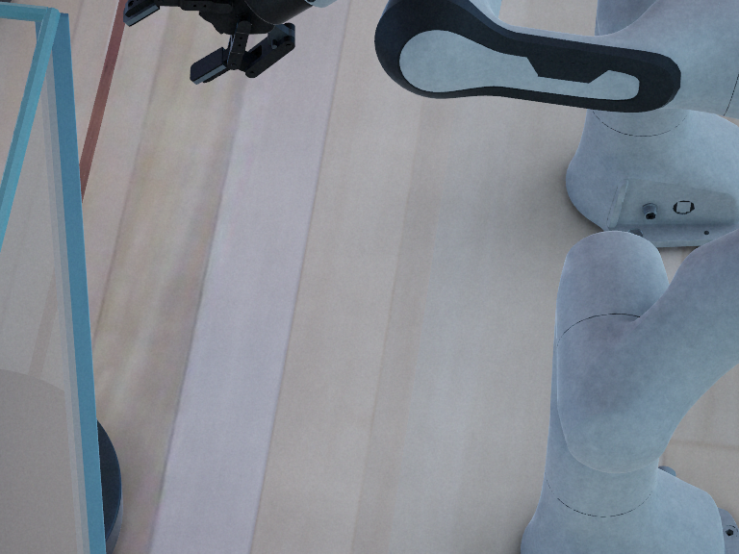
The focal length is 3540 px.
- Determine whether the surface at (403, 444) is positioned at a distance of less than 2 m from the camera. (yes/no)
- No.
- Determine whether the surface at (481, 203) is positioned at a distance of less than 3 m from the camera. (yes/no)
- No.
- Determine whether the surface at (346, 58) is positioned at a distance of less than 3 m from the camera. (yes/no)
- No.
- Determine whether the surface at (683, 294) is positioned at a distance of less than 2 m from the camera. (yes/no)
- No.
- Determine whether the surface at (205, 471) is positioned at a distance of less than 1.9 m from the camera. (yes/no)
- No.
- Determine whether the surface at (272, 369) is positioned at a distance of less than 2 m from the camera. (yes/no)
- No.
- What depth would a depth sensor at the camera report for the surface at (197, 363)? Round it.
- 3.7 m.
